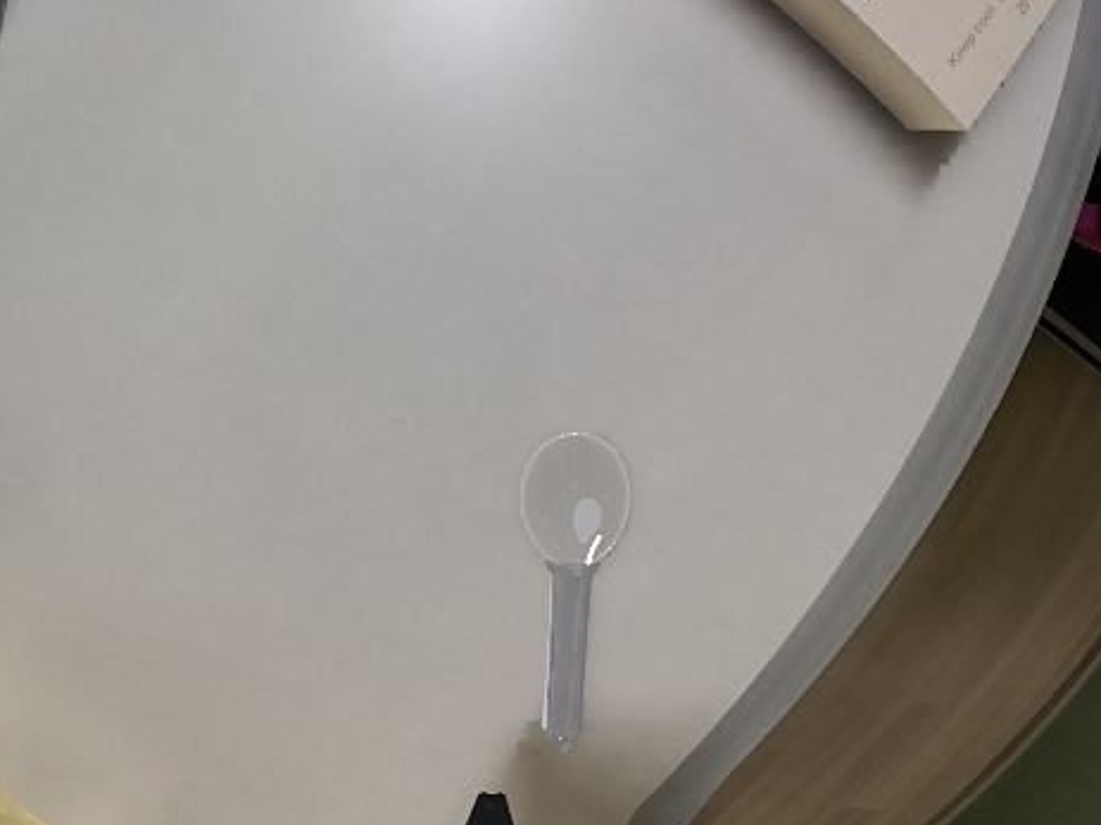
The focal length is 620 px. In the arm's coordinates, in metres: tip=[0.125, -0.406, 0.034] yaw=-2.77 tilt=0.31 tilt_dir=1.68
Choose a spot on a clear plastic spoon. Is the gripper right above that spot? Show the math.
Clear plastic spoon: pixel (567, 469)
Spot straight below the gripper: (518, 636)
Offset right in the picture ≈ 0.012 m
Offset up in the picture ≈ 0.060 m
Picture right, in the arm's axes = (cos(yaw), sin(yaw)) = (cos(-2.77), sin(-2.77)) = (-0.932, -0.363)
Picture up, in the arm's axes = (-sin(yaw), cos(yaw)) = (0.363, -0.932)
Move = offset right * picture right + offset up * picture up = 0.012 * (-0.932, -0.363) + 0.060 * (0.363, -0.932) = (0.011, -0.060) m
Target = tip + move = (0.125, -0.406) + (0.011, -0.060) = (0.136, -0.466) m
Length of the move = sqrt(0.011^2 + (-0.060)^2) = 0.061 m
Lined up (within 0.02 m)? 0.061 >= 0.02, so no
